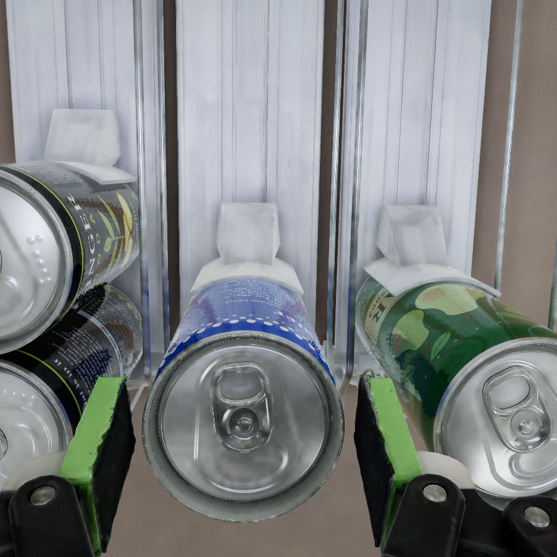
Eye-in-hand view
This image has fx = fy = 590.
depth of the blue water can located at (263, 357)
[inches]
5.9 in.

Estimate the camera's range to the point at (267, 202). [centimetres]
27.3 cm.

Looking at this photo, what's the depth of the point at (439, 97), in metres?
0.268 m.

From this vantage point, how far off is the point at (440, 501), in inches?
4.5 in.

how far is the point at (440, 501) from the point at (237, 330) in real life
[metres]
0.063 m.

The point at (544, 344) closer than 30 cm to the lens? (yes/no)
Yes.

